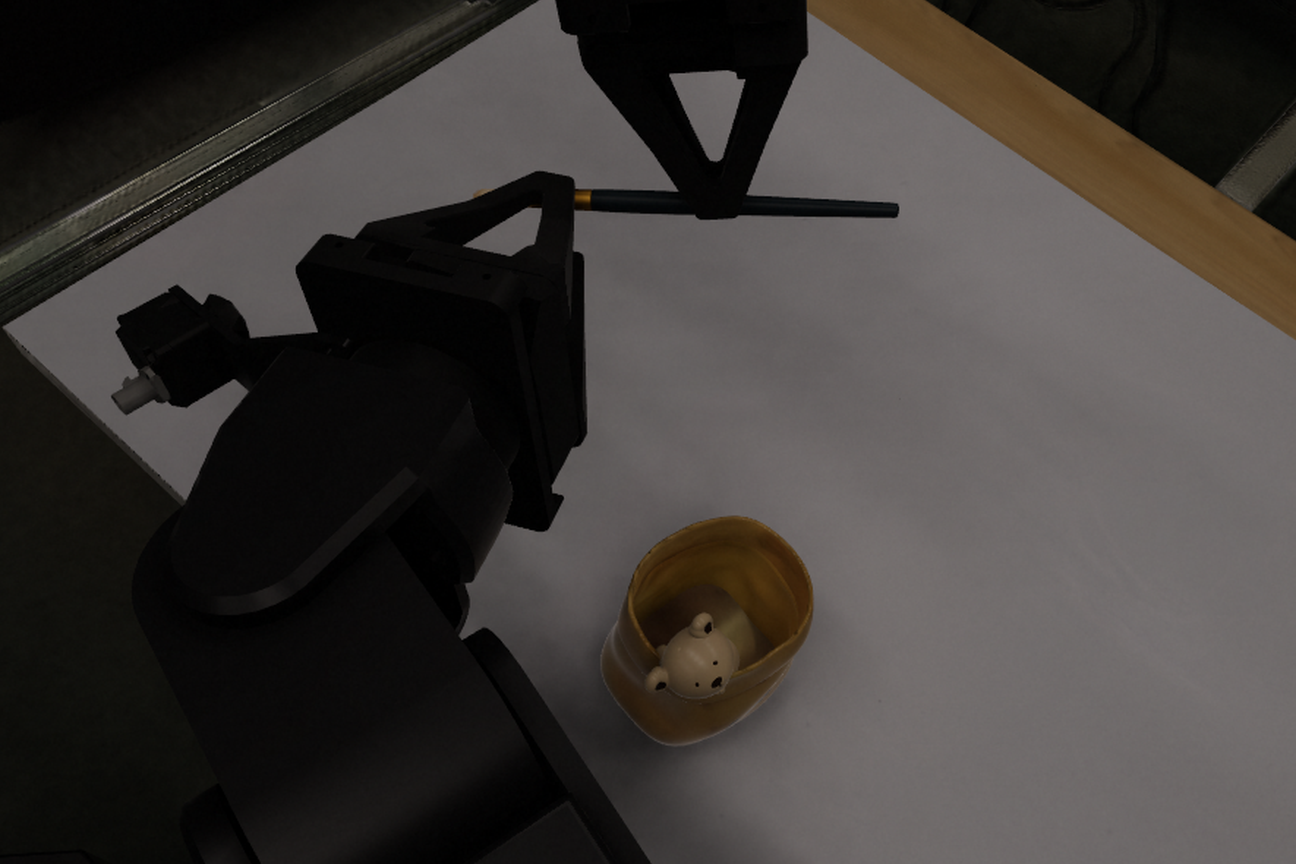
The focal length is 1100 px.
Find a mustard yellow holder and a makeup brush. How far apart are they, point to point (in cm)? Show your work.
Mustard yellow holder: pixel (746, 599), depth ≈ 51.3 cm
Makeup brush: pixel (765, 208), depth ≈ 38.6 cm
Difference across the image ≈ 15.1 cm
Depth difference = 51.3 - 38.6 = 12.7 cm
Straight-line distance = √(difference across the image² + depth difference²) = √(15.1² + 12.7²) = 19.7 cm
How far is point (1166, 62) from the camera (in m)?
1.837
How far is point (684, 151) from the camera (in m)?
0.363
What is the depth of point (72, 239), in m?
1.312
